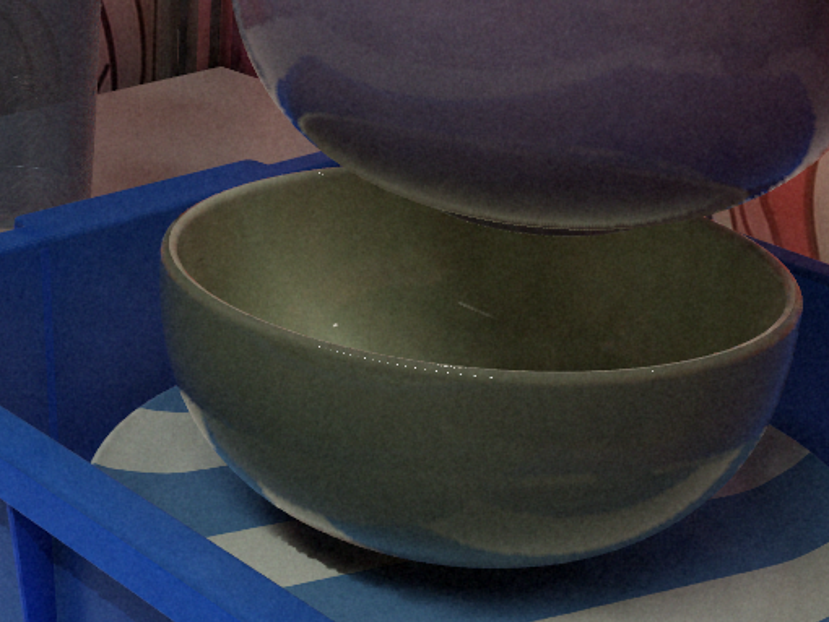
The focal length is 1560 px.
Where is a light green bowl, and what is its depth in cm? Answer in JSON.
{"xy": [312, 288], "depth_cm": 44.4}
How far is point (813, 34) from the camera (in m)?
0.302
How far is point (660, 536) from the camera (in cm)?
40.1
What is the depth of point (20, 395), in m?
0.433
